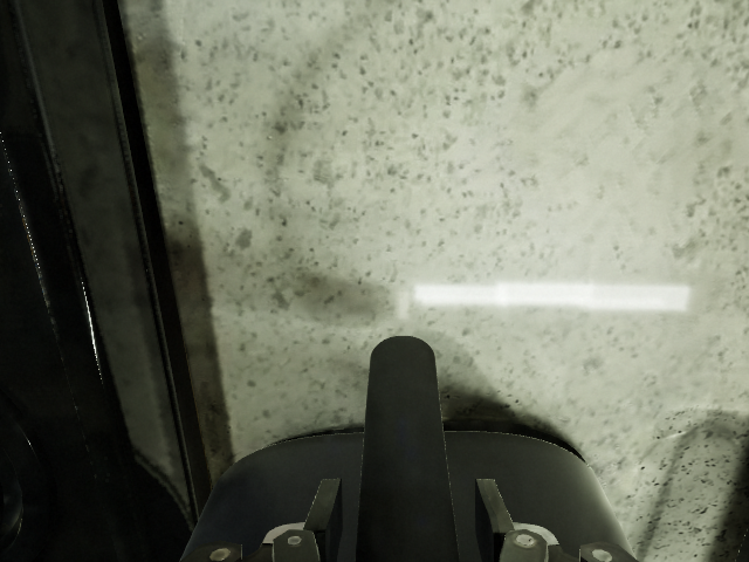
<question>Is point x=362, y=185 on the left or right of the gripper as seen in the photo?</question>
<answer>left</answer>
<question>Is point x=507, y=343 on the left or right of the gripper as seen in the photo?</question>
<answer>right</answer>
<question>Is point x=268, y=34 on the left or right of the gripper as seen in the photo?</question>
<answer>left</answer>
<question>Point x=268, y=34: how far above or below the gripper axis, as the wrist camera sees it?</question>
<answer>20.0 centimetres up</answer>
